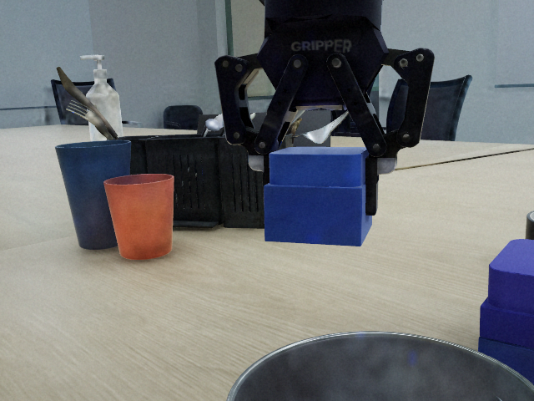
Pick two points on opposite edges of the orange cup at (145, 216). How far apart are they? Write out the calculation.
Physical span ≈ 6.5 cm
Opposite edges: (111, 216), (172, 216)
Span in pixels = 172 − 111 = 61 px
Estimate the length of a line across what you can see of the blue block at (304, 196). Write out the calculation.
Physical span ≈ 6.4 cm
Opposite edges: (263, 196), (365, 196)
Span in pixels = 365 − 263 = 102 px
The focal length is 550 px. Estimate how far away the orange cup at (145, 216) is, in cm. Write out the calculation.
Depth = focal length × physical span ÷ span in pixels = 550 × 6.5 ÷ 61 = 58.6 cm
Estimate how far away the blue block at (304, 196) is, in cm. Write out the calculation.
Depth = focal length × physical span ÷ span in pixels = 550 × 6.4 ÷ 102 = 34.5 cm
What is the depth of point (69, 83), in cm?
74.4
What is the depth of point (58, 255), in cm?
62.5
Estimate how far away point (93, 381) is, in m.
0.34
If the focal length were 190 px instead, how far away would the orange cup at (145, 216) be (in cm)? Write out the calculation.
Depth = focal length × physical span ÷ span in pixels = 190 × 6.5 ÷ 61 = 20.2 cm
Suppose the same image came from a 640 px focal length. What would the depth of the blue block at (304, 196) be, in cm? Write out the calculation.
Depth = focal length × physical span ÷ span in pixels = 640 × 6.4 ÷ 102 = 40.2 cm
